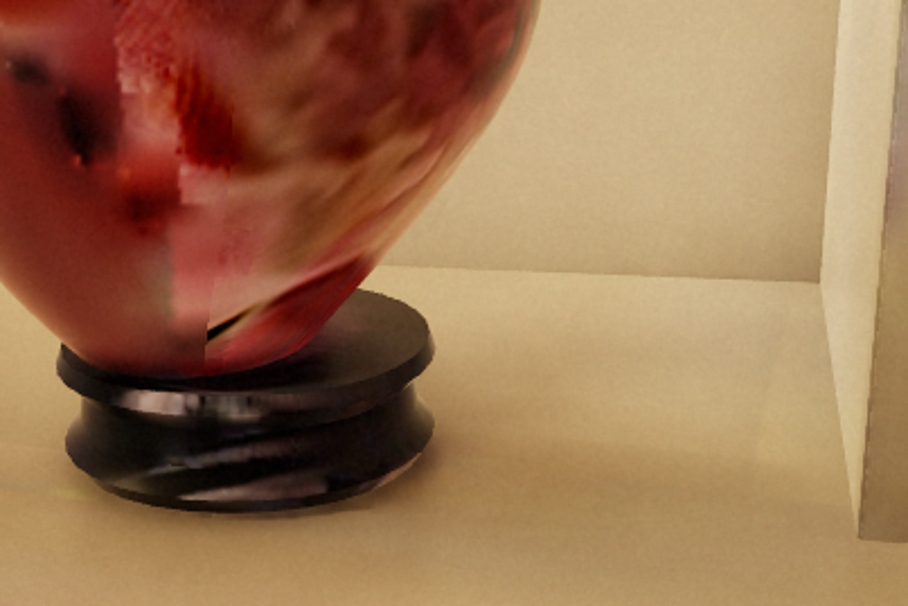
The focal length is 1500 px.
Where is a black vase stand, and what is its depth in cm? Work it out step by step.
Pixel: (219, 429)
Endpoints: (65, 447), (414, 383)
Size in the image = √((414 − 65)² + (447 − 383)²) = 355 px
Physical size ≈ 12.3 cm
Depth = focal length × physical size ÷ size in the image = 1500 × 12.3 ÷ 355 = 52.0 cm
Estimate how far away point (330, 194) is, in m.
0.429
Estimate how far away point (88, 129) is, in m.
0.404
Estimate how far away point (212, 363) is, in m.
0.485
